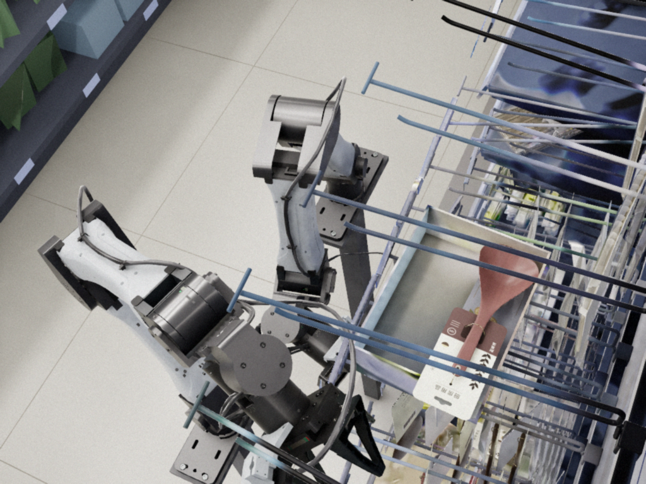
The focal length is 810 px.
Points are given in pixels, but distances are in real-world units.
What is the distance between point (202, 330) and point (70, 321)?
182.1cm

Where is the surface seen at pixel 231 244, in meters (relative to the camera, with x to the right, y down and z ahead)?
(-0.294, 0.007, 2.584)

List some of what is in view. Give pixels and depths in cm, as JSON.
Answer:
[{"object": "metal display hooks", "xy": [616, 126], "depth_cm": 120.3}]

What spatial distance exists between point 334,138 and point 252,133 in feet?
5.793

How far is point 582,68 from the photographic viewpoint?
833mm

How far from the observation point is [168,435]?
7.425 ft

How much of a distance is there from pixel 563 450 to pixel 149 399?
1351mm

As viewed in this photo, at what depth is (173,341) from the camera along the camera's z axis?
2.608 feet

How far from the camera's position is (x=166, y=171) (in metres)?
2.774

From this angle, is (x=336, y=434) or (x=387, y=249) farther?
(x=387, y=249)

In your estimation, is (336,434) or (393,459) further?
(393,459)

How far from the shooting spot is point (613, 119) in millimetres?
1214

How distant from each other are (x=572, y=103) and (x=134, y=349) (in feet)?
4.824

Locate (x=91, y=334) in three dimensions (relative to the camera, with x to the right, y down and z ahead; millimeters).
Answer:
(-706, 284, 2463)

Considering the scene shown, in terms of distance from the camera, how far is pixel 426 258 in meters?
1.096

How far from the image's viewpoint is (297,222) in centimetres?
111.1

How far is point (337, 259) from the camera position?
2509 millimetres

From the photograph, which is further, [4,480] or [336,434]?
[4,480]
